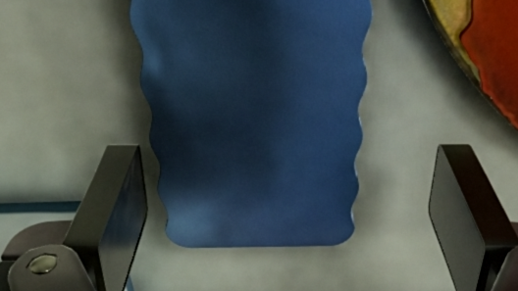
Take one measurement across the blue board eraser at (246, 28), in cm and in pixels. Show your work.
Real span ~ 5.1 cm
Endpoints: (133, 30), (369, 27)
Apparent span = sqrt((369 - 133)**2 + (30 - 27)**2) = 236 px
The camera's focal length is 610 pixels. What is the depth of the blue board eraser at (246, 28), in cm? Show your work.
Distance from the camera = focal length * real span / apparent span = 610 * 5.1 / 236 = 13.2 cm
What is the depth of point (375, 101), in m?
0.166
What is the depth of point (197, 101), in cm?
14.1
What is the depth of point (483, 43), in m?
0.144
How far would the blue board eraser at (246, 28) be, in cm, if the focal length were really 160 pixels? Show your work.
Distance from the camera = focal length * real span / apparent span = 160 * 5.1 / 236 = 3.5 cm
